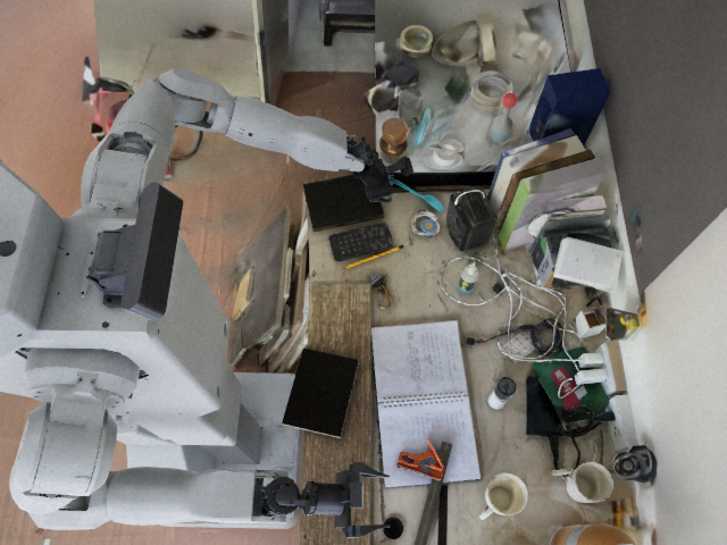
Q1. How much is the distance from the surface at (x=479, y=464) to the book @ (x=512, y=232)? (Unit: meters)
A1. 0.58

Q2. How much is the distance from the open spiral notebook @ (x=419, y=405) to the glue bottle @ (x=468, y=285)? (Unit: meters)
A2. 0.33

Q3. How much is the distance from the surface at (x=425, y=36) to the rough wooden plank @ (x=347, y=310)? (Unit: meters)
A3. 0.91

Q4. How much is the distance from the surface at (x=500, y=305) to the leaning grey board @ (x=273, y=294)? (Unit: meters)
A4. 0.86

